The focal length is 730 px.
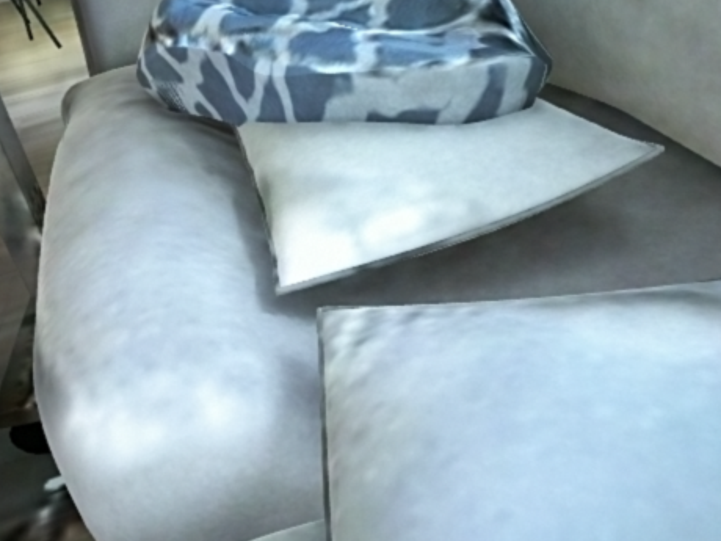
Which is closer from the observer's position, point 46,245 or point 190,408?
point 190,408

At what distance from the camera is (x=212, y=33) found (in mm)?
794

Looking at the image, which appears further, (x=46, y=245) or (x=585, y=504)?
(x=46, y=245)

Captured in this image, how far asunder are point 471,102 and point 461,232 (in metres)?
0.134

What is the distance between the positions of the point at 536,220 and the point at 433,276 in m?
0.141

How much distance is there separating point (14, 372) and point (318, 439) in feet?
2.224

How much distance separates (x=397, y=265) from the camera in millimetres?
729

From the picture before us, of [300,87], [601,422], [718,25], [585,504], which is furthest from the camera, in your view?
[300,87]

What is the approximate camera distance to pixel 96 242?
2.194 feet

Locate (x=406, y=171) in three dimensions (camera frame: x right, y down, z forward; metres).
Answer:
(0.040, -0.086, 0.640)

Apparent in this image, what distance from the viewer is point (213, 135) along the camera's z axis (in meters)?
0.912

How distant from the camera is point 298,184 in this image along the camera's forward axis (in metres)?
0.673

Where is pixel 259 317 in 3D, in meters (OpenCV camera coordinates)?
(-0.085, 0.039, 0.605)

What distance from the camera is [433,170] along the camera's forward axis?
63.7 centimetres

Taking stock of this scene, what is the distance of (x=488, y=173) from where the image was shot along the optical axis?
24.72 inches

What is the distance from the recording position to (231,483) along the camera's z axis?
1.719 ft

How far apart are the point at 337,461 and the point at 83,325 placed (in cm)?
27.4

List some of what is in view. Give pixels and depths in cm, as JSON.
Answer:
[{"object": "pillow", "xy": [411, 209], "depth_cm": 61.2}]
